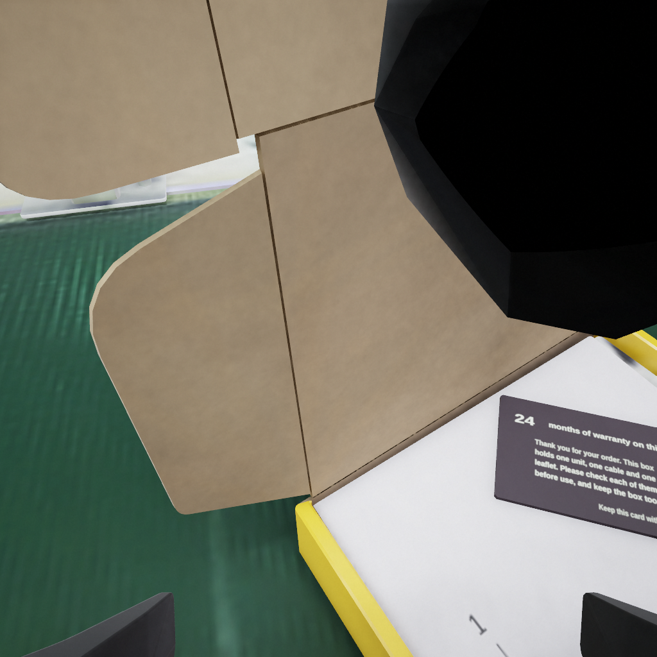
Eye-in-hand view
State whether the dark grey rectangle seen at (539, 463) appears left or right of the gripper.

Right

For point (396, 392), give the up-or-down offset from the gripper's boresight in the wrist image. Give it in inches.

1.1 in up

sideways + vertical offset from gripper axis to point (316, 20)
Give it in inches.

0.5 in to the left, 5.0 in up

Lateral offset, tool tip to point (524, 611) (inches)?

2.3 in to the right

What's the distance from my viewpoint to the dark grey rectangle seen at (539, 463) (inches)?

About 8.8 in

If you want to line up with point (396, 392), is it a left or a right move?

Right

How far does the hand have to reach forward to get level with point (316, 20) (inches)?

About 0.3 in

